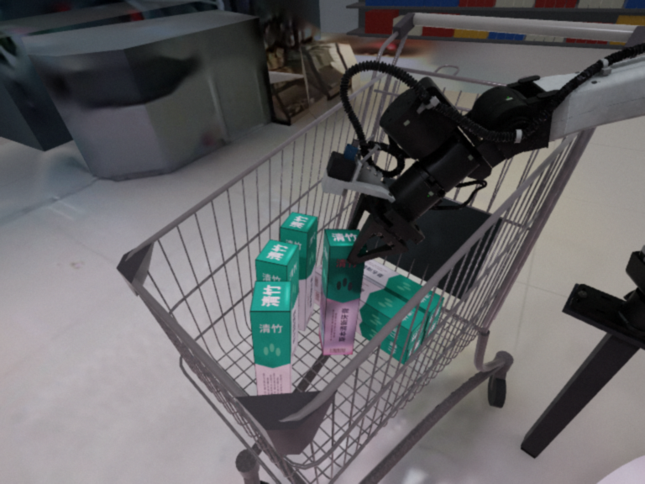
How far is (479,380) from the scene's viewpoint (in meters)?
0.931

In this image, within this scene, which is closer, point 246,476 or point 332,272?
point 332,272

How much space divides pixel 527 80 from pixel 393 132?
162 mm

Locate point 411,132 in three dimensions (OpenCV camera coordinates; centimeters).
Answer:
(9.9, -12.1, 38.7)

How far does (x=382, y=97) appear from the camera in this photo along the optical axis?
0.709 m

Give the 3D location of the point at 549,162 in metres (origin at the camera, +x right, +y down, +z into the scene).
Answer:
(0.285, -0.100, 0.439)

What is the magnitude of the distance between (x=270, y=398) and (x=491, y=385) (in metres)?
1.015

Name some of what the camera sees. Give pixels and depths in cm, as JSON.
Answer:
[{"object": "grey metal shopping cart", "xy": [451, 249], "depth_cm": 69.8}, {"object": "carton", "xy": [339, 334], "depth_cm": 56.1}]

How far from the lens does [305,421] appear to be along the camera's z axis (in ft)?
0.861

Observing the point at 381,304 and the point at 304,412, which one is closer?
the point at 304,412

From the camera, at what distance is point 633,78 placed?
34.6 centimetres

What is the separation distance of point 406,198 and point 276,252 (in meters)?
0.190

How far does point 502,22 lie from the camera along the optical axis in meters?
0.604

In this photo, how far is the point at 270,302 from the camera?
16.03 inches

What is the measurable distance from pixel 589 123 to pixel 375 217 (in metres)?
0.246

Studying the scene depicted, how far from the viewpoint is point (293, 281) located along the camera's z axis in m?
0.514

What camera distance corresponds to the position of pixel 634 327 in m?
0.590

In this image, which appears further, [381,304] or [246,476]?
[246,476]
